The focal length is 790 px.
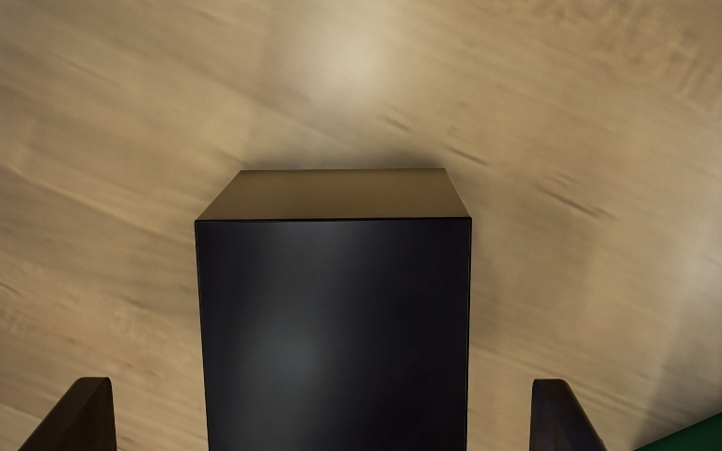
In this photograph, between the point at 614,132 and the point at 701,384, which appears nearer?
the point at 614,132

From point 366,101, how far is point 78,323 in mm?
122

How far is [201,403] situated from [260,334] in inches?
3.60

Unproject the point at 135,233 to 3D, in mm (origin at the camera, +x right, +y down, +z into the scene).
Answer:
(-74, 3, 257)

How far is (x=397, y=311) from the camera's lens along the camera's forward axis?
0.191m

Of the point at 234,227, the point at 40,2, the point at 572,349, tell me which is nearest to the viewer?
the point at 234,227

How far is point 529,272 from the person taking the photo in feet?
0.853

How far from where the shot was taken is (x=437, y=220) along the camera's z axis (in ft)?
0.609

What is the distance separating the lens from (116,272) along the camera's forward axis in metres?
0.260

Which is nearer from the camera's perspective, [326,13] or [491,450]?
[326,13]

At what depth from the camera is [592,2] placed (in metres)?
0.239

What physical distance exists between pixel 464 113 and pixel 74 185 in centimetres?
12.7

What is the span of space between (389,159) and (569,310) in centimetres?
7.9

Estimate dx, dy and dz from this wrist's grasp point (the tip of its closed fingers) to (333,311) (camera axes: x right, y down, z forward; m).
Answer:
(0.001, -0.016, 0.017)

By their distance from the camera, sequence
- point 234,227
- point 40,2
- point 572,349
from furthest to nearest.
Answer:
point 572,349 → point 40,2 → point 234,227

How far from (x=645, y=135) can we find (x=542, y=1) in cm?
5.4

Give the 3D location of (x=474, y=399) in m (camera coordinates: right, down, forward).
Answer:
(0.039, 0.060, 0.271)

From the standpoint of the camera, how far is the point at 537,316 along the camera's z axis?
264mm

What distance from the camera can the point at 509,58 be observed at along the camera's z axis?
0.798ft

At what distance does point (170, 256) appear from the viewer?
0.850 feet

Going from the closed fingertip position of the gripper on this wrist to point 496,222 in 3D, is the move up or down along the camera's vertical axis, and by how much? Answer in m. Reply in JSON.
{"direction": "up", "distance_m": 0.038}

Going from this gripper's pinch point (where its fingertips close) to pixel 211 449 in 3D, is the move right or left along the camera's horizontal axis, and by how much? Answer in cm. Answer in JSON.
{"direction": "left", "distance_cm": 3.0}

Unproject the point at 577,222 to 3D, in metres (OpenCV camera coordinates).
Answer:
(0.070, -0.001, 0.256)

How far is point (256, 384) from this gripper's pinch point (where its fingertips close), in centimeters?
2.9

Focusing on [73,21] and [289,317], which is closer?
[289,317]

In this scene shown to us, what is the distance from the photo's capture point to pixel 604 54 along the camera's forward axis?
0.243 m

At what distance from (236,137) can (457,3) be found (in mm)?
80
